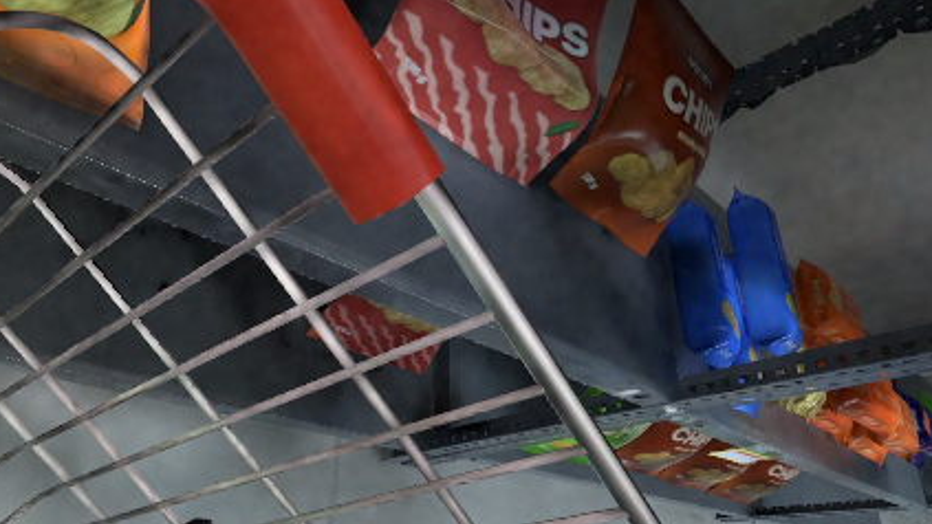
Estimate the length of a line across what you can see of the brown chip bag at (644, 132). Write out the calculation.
Physical size ≈ 23.4 cm
Edges: (604, 226), (693, 19)
Apparent size = √((693 - 604)² + (226 - 19)²) = 225 px
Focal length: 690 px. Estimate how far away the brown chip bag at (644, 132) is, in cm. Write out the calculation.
Distance from the camera = focal length · physical size / apparent size = 690 · 23.4 / 225 = 71.8 cm
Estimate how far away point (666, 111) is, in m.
0.649
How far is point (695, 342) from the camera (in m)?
0.828
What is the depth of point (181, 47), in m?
0.160
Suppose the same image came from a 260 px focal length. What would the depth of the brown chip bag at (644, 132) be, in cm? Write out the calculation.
Distance from the camera = focal length · physical size / apparent size = 260 · 23.4 / 225 = 27.0 cm
